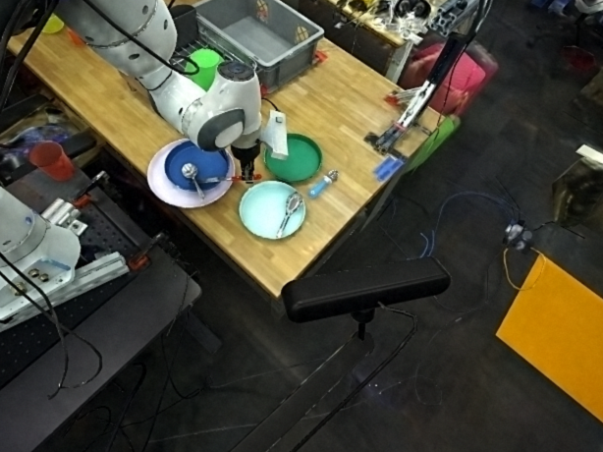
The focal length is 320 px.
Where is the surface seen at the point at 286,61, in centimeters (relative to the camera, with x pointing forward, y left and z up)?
(106.6, 5.0, 54.7)

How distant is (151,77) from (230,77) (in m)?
0.134

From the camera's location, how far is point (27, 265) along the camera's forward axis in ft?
2.046

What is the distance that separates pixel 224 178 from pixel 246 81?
368mm

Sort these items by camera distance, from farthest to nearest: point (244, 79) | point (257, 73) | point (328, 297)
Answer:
1. point (257, 73)
2. point (244, 79)
3. point (328, 297)

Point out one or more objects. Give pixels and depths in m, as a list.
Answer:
- light purple plate (186, 200): 0.906 m
- grey plastic bin (240, 12): 1.271 m
- red plastic cup (60, 170): 0.854 m
- light turquoise plate (260, 208): 0.918 m

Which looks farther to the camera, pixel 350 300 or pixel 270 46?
pixel 270 46

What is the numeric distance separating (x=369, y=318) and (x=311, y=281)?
3.36 inches

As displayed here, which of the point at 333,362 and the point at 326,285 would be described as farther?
the point at 333,362

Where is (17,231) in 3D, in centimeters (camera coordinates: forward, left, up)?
(57.3, 50.9, -1.0)

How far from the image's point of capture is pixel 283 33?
1252 mm

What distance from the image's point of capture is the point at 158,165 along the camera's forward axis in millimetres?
949

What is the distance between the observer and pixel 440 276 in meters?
0.317

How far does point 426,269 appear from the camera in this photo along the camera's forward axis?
1.057ft

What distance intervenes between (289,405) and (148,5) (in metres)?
0.466

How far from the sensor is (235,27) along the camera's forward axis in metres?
1.276

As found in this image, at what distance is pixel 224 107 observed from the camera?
59.4 centimetres

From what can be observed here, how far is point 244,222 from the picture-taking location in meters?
0.879
